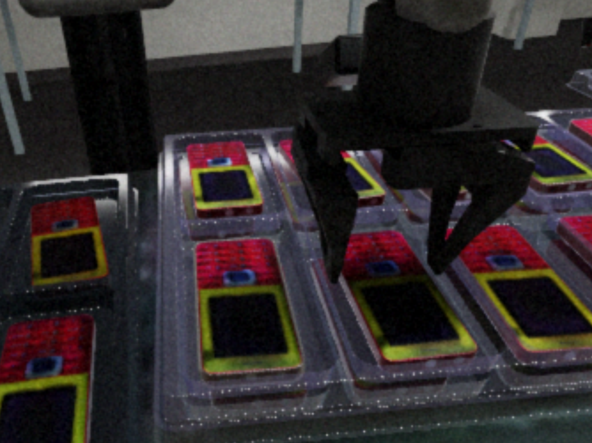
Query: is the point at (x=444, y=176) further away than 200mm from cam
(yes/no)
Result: yes
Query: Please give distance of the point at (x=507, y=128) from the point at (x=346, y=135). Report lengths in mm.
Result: Approximately 75mm.
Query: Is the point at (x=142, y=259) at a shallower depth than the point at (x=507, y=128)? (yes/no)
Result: no
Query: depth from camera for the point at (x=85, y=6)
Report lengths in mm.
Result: Close to 596mm.
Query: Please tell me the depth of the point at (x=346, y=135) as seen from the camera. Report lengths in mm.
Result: 262mm or so.
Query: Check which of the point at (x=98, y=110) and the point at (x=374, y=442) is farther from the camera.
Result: The point at (x=98, y=110) sits farther back.
